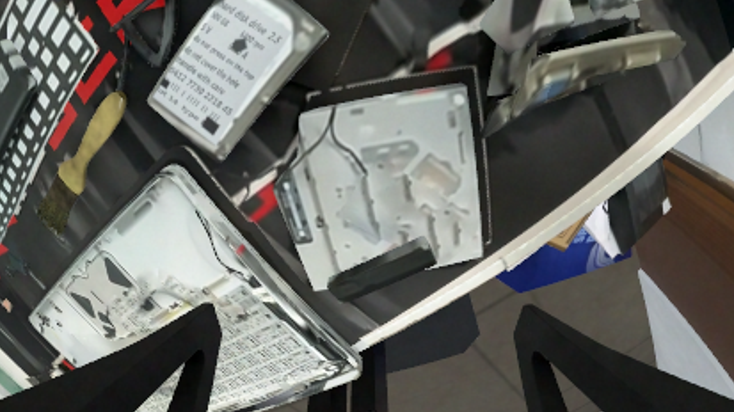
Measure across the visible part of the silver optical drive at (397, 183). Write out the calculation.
Physical size: about 13.1 cm
Endpoints: (279, 207), (476, 168)
Size in pixels = sqrt((476 - 279)^2 + (207 - 168)^2) = 201 px
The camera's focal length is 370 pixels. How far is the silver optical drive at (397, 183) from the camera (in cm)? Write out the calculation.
Depth = focal length * physical size / size in pixels = 370 * 13.1 / 201 = 24.1 cm
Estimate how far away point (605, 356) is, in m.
0.07
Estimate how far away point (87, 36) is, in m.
0.19
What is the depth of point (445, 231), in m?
0.25
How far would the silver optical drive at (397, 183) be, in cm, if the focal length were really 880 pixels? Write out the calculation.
Depth = focal length * physical size / size in pixels = 880 * 13.1 / 201 = 57.4 cm
